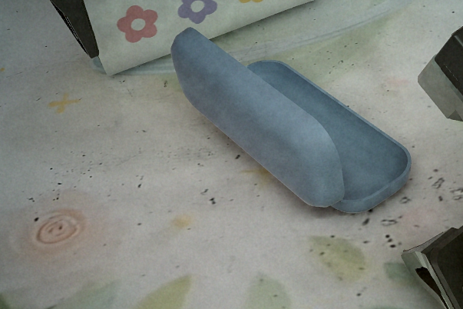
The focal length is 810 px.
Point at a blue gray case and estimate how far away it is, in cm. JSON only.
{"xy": [322, 135], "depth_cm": 42.6}
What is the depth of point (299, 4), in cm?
64.8
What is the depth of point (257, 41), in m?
0.622
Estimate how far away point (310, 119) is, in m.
0.431
